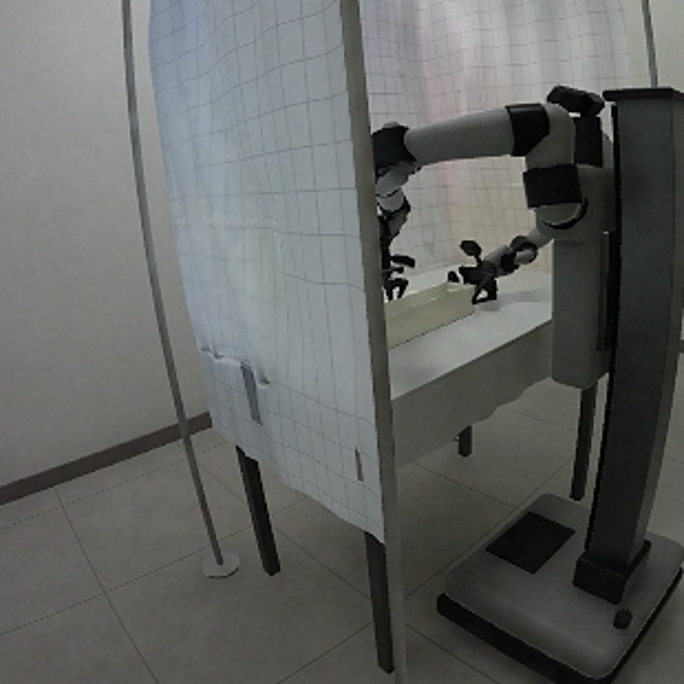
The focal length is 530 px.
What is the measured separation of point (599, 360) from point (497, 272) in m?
0.452

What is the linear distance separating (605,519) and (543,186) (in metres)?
0.692

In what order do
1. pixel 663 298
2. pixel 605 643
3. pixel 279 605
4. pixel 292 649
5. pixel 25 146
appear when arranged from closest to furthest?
pixel 663 298 < pixel 605 643 < pixel 292 649 < pixel 279 605 < pixel 25 146

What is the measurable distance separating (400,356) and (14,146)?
167.0cm

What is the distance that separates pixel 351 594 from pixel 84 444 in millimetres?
1344

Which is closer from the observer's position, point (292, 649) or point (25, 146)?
point (292, 649)

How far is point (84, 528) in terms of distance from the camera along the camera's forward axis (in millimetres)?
1696

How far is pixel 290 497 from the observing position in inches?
72.64

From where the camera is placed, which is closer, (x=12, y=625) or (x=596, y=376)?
(x=596, y=376)

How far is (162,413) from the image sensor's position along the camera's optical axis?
226.7cm

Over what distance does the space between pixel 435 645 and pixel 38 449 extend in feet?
5.571

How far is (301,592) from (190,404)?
3.959ft

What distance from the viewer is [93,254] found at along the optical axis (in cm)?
193.9

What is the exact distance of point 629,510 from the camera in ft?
2.996

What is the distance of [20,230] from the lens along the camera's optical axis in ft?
5.663

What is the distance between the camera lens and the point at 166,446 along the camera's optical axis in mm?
2275

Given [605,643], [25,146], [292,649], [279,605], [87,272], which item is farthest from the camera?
[87,272]

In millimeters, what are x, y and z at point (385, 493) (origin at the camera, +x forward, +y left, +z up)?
(697, -58, -206)

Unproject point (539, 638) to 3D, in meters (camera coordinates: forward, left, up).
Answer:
(0.945, -0.413, -0.633)

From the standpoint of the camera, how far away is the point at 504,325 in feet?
3.688

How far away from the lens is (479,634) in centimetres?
108.3

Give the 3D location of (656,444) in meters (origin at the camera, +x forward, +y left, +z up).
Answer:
(0.863, -0.591, -0.198)

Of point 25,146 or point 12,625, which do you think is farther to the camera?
point 25,146
